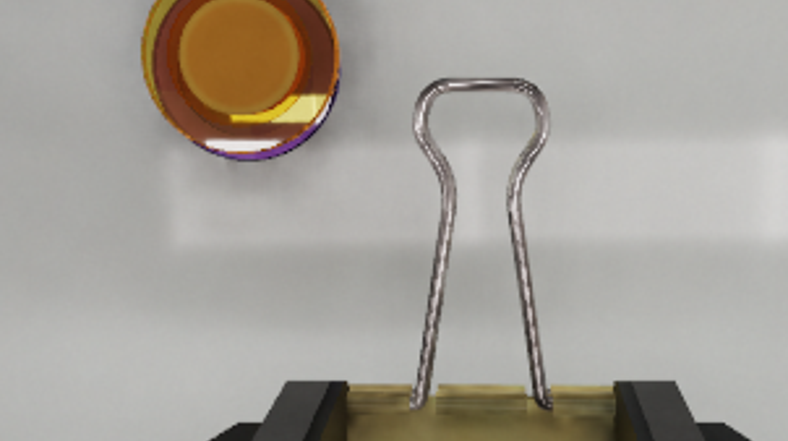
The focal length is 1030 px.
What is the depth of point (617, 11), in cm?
16.8
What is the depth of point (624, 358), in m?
0.18
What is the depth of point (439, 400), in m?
0.12
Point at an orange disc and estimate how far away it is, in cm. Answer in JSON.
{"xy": [272, 61], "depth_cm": 15.6}
